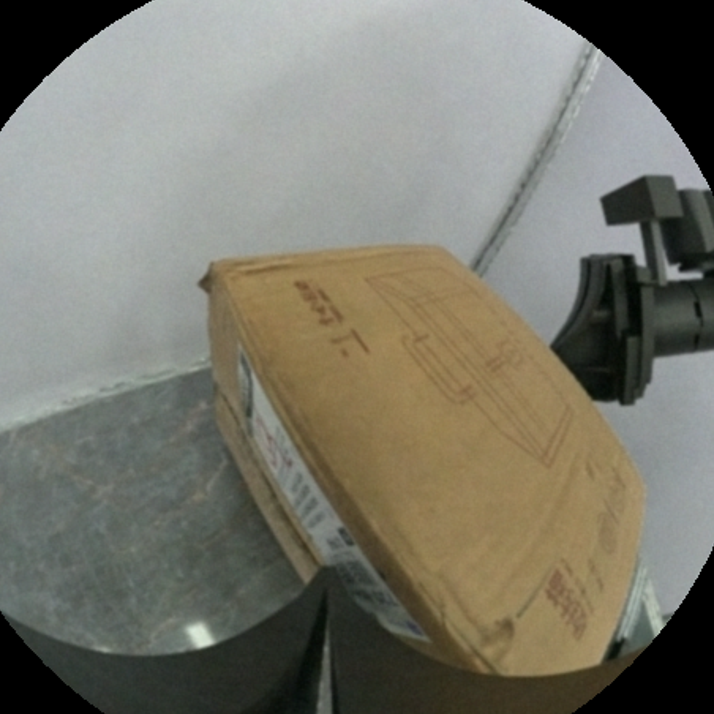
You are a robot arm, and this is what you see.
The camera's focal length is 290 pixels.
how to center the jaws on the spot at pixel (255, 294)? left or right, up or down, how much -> 3 cm to the left, 10 cm up
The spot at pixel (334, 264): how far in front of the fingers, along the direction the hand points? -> approx. 9 cm
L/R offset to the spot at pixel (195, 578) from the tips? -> 11 cm to the left
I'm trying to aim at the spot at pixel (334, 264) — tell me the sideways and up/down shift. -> 0 cm to the right, 11 cm up
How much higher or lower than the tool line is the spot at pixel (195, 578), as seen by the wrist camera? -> 10 cm down
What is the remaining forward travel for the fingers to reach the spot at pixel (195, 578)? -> approx. 4 cm
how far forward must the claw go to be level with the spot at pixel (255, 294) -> approx. 5 cm
